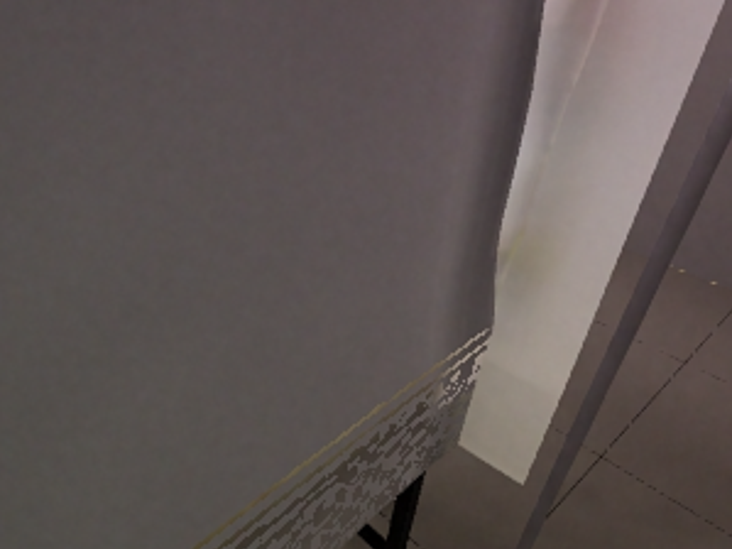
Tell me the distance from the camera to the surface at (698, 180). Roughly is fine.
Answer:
0.7 m
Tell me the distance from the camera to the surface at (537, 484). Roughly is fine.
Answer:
1.6 m
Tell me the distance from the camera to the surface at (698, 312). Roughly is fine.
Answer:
2.4 m
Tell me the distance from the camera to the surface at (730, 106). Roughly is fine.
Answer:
0.6 m
